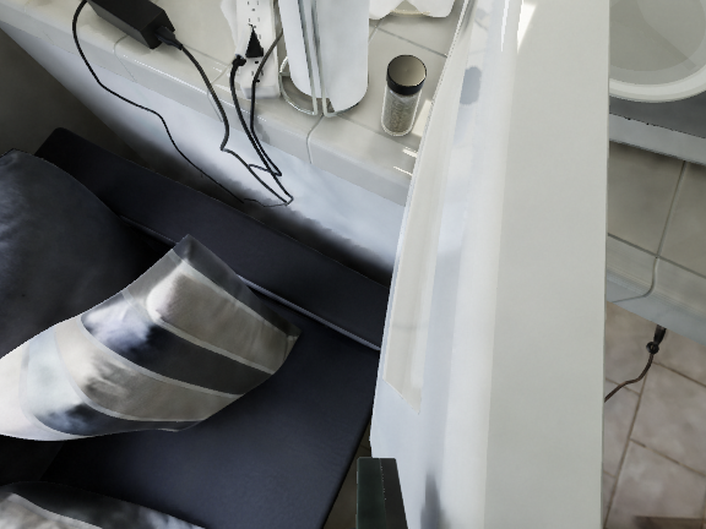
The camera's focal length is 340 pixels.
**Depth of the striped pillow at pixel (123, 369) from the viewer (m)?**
The camera is separated from the striped pillow at pixel (123, 369) by 0.531 m.

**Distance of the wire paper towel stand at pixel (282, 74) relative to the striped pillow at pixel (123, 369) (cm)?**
The striped pillow at pixel (123, 369) and the wire paper towel stand at pixel (282, 74) sit about 49.3 cm from each other.

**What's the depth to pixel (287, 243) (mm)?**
The distance from the camera to pixel (287, 243) is 738 mm.

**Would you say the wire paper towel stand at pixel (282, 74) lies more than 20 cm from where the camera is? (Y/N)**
Y

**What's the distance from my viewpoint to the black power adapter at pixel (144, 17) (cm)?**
The black power adapter at pixel (144, 17) sits 46.2 cm from the camera.

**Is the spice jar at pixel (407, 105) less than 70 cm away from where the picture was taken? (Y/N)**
Y

